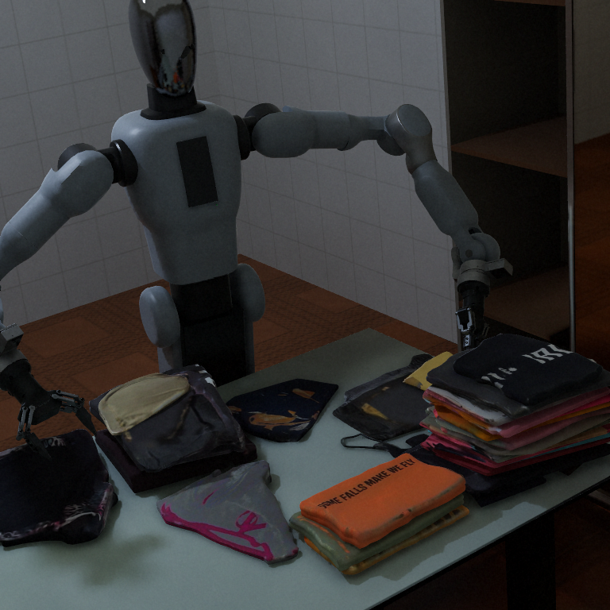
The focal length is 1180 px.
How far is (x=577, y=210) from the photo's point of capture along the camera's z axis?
123.49 inches

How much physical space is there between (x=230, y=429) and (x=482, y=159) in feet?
5.227

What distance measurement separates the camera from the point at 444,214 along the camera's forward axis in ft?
9.077

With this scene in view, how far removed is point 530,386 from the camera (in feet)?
7.048

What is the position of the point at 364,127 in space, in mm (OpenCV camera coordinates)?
(140, -420, 2802)

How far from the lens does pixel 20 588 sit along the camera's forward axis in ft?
6.781

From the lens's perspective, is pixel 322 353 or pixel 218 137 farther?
pixel 322 353

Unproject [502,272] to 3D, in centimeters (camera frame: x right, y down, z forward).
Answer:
(44.8, -7.3, 269.0)

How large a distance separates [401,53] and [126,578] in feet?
8.910

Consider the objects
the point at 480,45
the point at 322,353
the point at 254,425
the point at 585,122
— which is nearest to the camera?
the point at 254,425

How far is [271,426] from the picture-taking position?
2486mm

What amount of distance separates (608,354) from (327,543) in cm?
143.8

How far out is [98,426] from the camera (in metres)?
4.209

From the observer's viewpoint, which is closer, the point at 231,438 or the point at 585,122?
the point at 231,438

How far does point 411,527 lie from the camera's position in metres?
2.064

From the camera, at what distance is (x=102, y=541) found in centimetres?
218.1

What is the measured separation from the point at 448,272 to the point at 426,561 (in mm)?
2524
